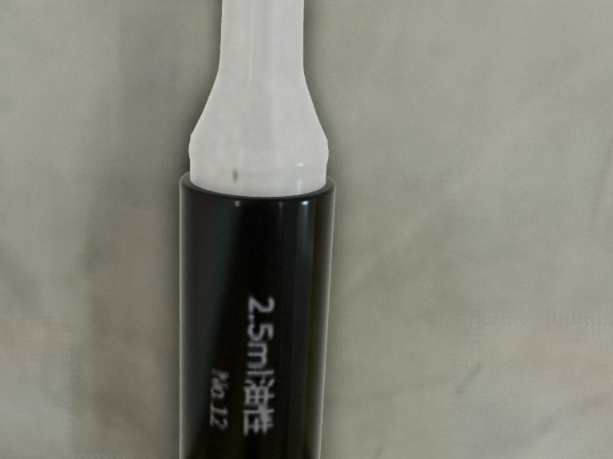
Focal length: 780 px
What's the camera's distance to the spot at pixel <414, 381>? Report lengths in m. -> Depth: 0.099 meters.
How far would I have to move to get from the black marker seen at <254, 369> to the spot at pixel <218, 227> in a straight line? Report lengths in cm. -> Estimated: 1.4 centimeters.
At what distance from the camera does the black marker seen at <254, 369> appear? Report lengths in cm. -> 7.2 centimeters or so.
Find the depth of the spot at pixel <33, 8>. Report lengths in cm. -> Roughly 8.5 centimeters.
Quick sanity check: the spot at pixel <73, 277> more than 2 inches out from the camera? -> yes
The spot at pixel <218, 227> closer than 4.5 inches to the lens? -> yes
